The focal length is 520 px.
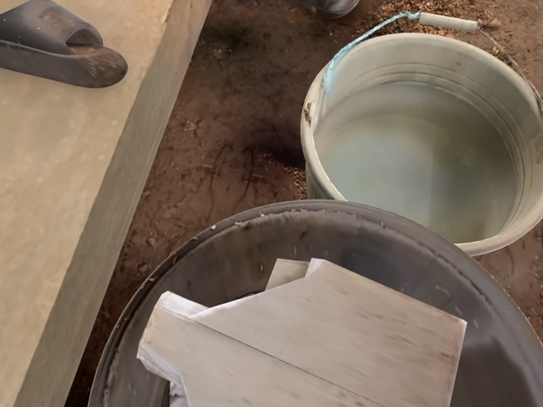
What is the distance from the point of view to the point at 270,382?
40.4 cm

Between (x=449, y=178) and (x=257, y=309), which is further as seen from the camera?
(x=449, y=178)

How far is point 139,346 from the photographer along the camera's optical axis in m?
0.42

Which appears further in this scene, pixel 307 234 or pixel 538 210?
pixel 538 210

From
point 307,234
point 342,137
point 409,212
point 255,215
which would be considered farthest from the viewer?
point 342,137

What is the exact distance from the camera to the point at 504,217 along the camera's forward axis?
69.3cm

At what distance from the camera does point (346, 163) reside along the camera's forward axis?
28.52 inches

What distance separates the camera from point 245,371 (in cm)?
40.7

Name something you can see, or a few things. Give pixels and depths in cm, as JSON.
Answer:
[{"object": "bucket", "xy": [400, 139], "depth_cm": 74.3}, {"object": "grey slide sandal", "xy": [12, 41], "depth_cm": 67.1}]

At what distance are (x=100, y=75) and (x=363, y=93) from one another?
37.9 centimetres

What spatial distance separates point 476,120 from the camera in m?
0.76

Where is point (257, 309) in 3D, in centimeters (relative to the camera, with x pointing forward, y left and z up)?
(42.4, 1.1, -8.6)

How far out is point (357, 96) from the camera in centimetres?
77.4

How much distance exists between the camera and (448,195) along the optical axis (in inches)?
27.79

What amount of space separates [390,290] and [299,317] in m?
0.08

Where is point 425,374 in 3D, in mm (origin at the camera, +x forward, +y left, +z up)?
(410, -120, -133)

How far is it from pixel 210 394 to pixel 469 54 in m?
0.56

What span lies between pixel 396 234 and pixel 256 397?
8.69 inches
